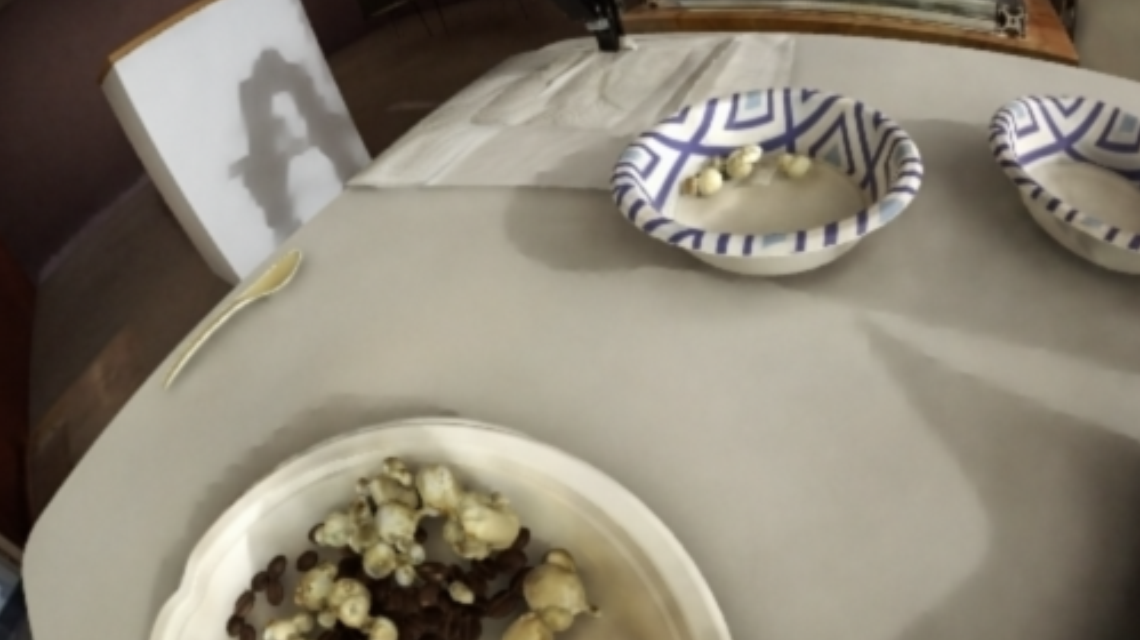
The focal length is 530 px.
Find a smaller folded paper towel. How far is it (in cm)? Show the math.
Position in the image: (599, 78)
Edge pixels: (471, 122), (687, 63)
Apparent size = √((687 − 471)² + (122 − 63)²) = 224 px
Real size ≈ 19.9 cm
Depth = focal length × real size / apparent size = 530 × 19.9 / 224 = 47.1 cm
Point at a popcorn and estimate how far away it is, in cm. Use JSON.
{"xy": [400, 529], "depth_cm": 15.3}
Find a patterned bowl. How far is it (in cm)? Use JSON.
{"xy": [789, 225], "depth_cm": 25.0}
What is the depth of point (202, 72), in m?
1.388
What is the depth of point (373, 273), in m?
0.306
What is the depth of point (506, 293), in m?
0.262
